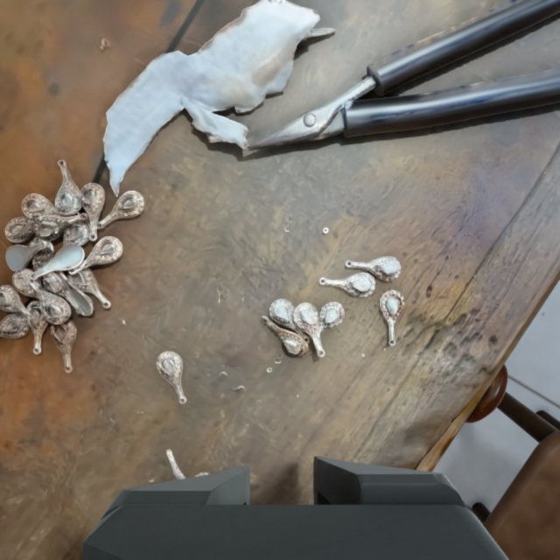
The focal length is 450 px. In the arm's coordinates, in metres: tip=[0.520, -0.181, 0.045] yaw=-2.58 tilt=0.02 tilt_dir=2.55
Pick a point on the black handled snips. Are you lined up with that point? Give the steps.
Black handled snips: at (332, 122)
Going straight down, the gripper lands at: (281, 440)
Offset right in the image: about 0.020 m
Offset up in the image: about 0.131 m
Image right, in the arm's axes = (cos(yaw), sin(yaw)) = (cos(-2.58), sin(-2.58)) = (-0.846, -0.533)
Image up, in the arm's axes = (-sin(yaw), cos(yaw)) = (0.533, -0.846)
Move = offset right * image right + offset up * image up = 0.020 * (-0.846, -0.533) + 0.131 * (0.533, -0.846) = (0.053, -0.121) m
Goal = tip + move = (0.520, -0.181) + (0.053, -0.121) = (0.573, -0.302) m
Length of the move = sqrt(0.053^2 + (-0.121)^2) = 0.132 m
Lined up (within 0.02 m)? 0.132 >= 0.02, so no
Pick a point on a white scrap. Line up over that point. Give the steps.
White scrap: at (255, 62)
Going straight down, the gripper lands at: (281, 440)
Offset right in the image: about -0.010 m
Offset up in the image: about 0.149 m
Image right, in the arm's axes = (cos(yaw), sin(yaw)) = (cos(-2.58), sin(-2.58)) = (-0.846, -0.533)
Image up, in the arm's axes = (-sin(yaw), cos(yaw)) = (0.533, -0.846)
Move = offset right * image right + offset up * image up = -0.010 * (-0.846, -0.533) + 0.149 * (0.533, -0.846) = (0.088, -0.121) m
Goal = tip + move = (0.520, -0.181) + (0.088, -0.121) = (0.608, -0.302) m
Length of the move = sqrt(0.088^2 + (-0.121)^2) = 0.150 m
Lined up before the move (within 0.02 m)? 0.150 >= 0.02, so no
